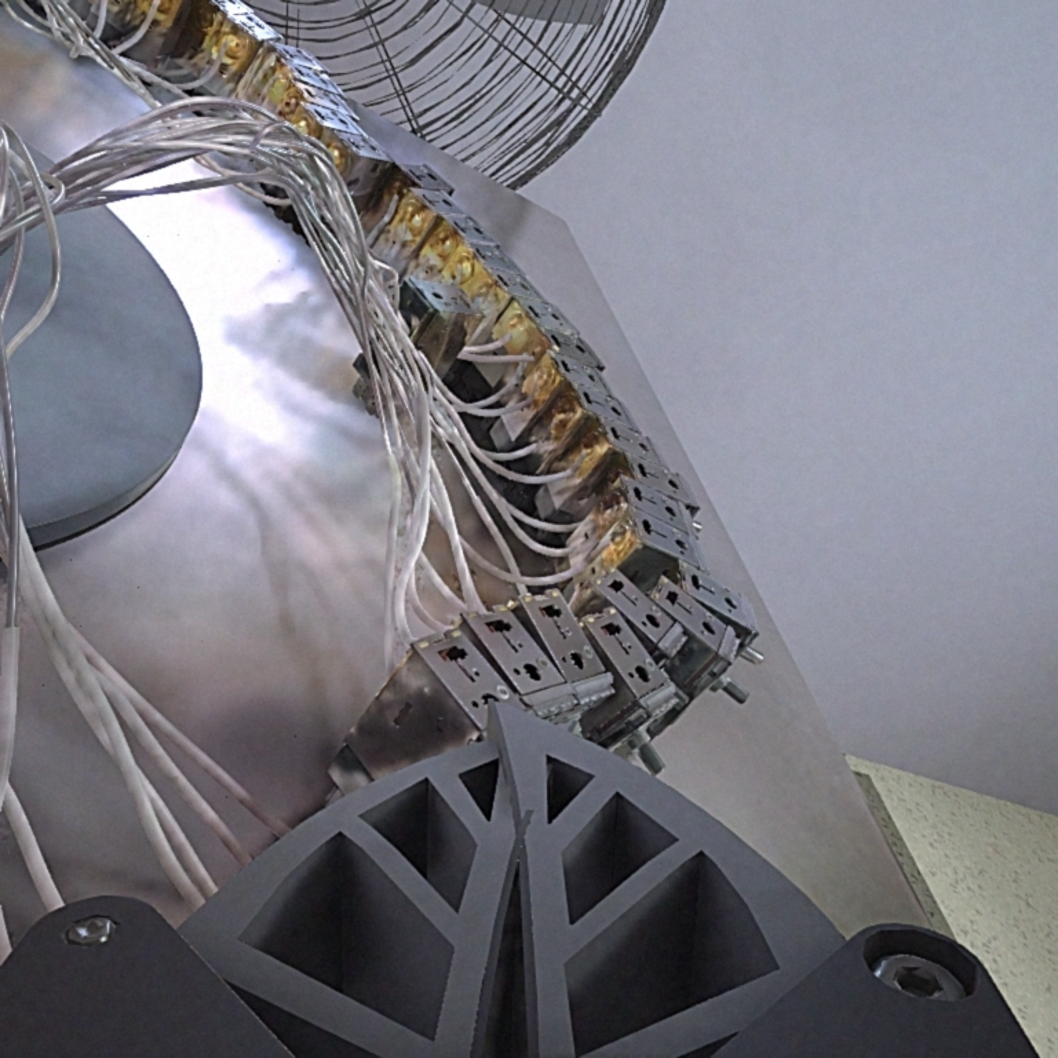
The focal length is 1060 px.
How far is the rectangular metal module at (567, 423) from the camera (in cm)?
52.0
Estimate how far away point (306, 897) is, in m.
0.080
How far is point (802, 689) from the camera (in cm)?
56.8
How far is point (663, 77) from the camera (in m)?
1.361
